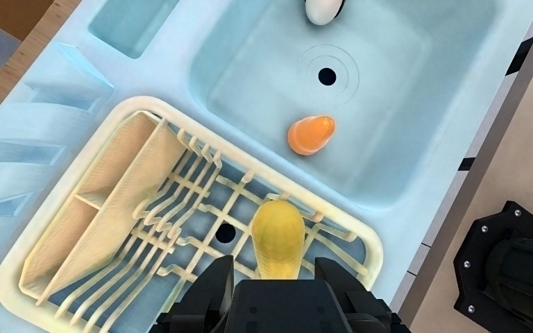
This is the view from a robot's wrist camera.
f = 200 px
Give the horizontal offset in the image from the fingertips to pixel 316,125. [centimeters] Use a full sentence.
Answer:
The left/right gap between the gripper fingers and pixel 316,125 measures 2.9cm to the right.
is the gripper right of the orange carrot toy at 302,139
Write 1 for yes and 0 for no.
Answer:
0
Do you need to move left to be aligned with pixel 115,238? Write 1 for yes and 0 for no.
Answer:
1
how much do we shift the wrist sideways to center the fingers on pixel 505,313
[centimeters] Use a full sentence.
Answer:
Compared with the fingertips, pixel 505,313 sits off to the side by 29.4cm to the right.
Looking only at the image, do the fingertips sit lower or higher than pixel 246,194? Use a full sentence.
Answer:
In the image, the fingertips appear lower than pixel 246,194.
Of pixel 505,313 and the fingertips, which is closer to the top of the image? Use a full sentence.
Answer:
The fingertips are nearer the top of the image than pixel 505,313.
